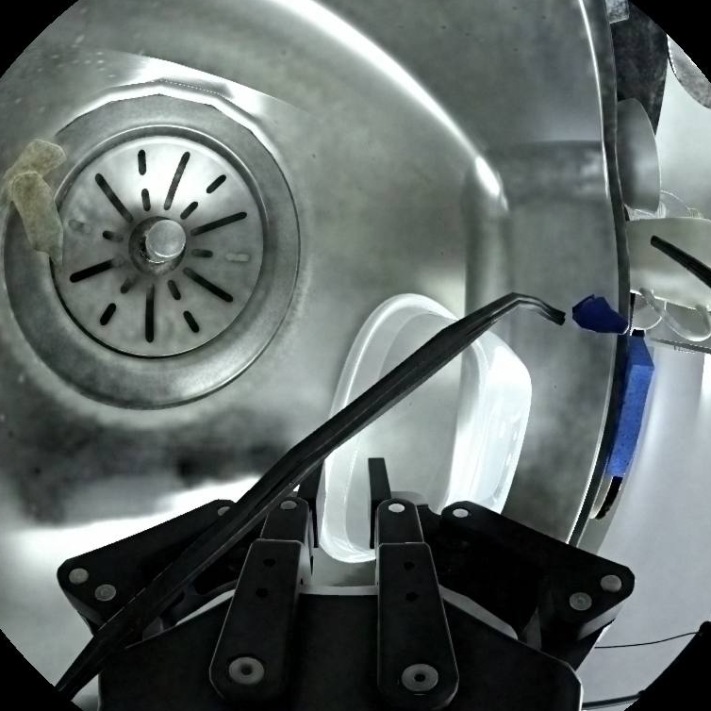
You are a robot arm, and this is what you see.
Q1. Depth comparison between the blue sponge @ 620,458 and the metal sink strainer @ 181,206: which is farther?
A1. the blue sponge

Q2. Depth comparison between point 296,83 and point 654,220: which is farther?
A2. point 654,220

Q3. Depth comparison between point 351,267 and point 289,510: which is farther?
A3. point 351,267

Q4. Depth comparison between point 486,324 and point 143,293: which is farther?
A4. point 143,293

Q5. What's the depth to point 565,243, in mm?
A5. about 214 mm

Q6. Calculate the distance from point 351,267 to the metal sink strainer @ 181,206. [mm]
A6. about 84 mm

